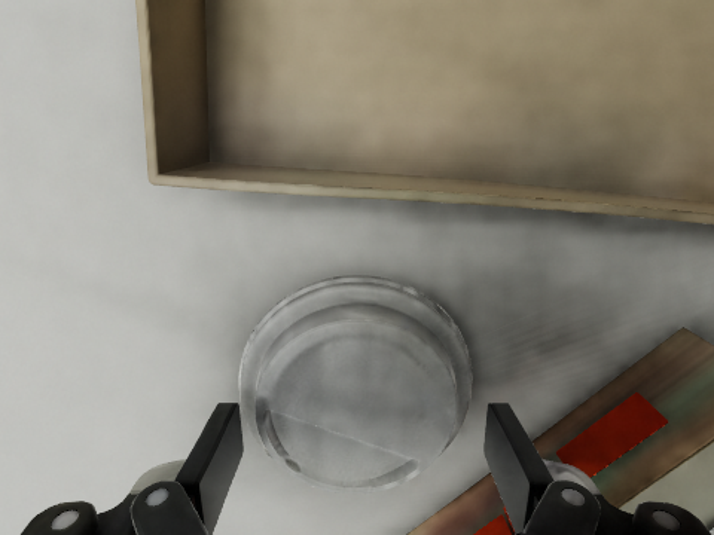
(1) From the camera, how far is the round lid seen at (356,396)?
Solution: 0.147 m
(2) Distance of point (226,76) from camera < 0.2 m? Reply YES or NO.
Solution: YES
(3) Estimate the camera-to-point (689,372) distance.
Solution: 0.148 m
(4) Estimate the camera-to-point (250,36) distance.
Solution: 0.127 m
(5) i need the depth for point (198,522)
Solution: 0.092 m
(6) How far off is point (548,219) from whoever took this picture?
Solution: 0.149 m
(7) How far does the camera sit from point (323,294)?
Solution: 0.147 m
